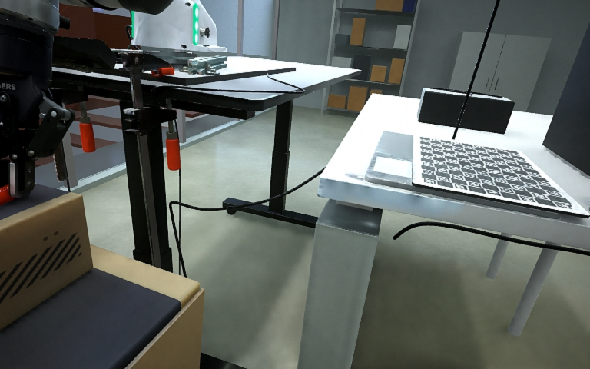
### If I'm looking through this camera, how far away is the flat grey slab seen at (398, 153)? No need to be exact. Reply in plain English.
The depth is 0.6 m.

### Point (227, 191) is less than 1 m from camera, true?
No.

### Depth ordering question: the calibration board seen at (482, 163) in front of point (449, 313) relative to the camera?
Yes.

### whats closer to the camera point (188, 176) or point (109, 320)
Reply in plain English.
It's point (109, 320).

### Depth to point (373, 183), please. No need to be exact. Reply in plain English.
Somewhere near 0.5 m.

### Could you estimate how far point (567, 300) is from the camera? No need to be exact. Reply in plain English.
1.4 m.

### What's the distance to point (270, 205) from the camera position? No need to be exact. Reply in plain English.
Roughly 1.7 m.

